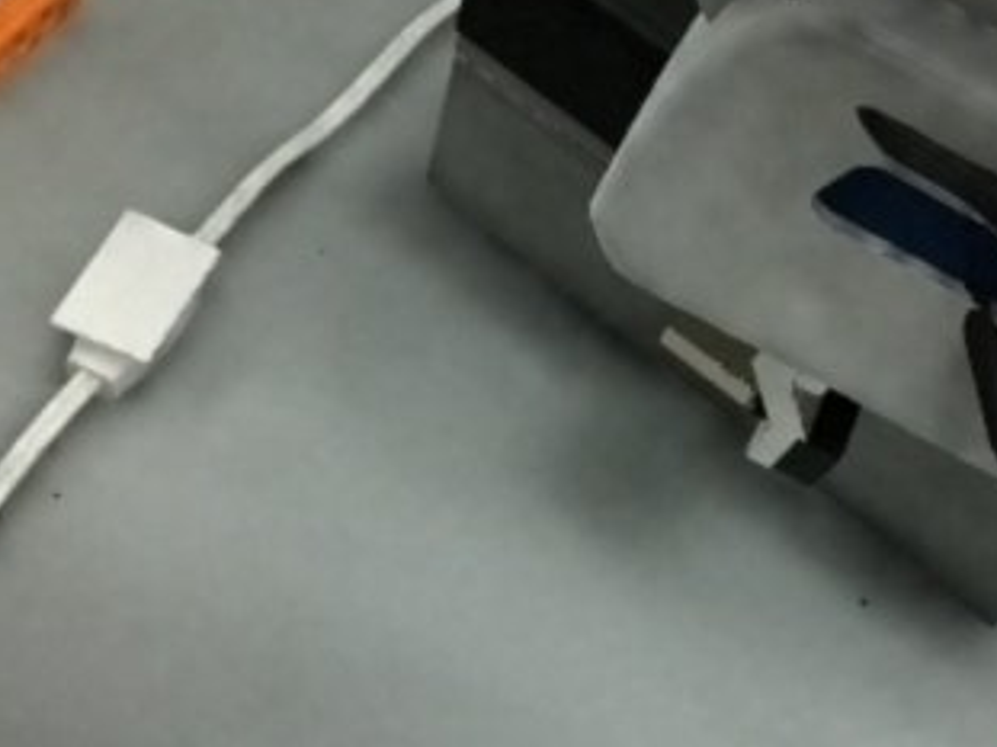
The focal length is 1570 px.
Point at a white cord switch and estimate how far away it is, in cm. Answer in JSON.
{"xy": [161, 293], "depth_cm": 46.5}
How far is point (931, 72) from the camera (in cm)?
20.2
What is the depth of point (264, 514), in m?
0.463
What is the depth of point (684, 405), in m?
0.531
